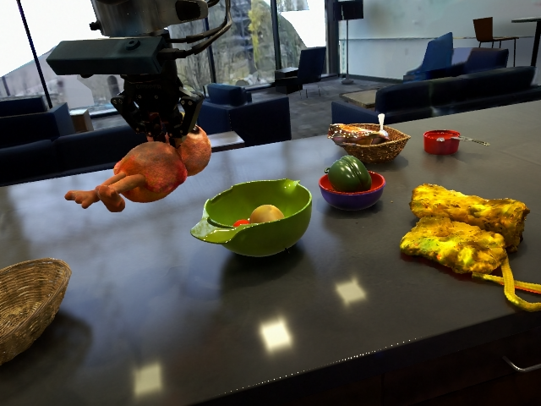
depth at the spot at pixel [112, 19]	45.8cm.
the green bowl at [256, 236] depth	62.7cm.
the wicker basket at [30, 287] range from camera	63.8cm.
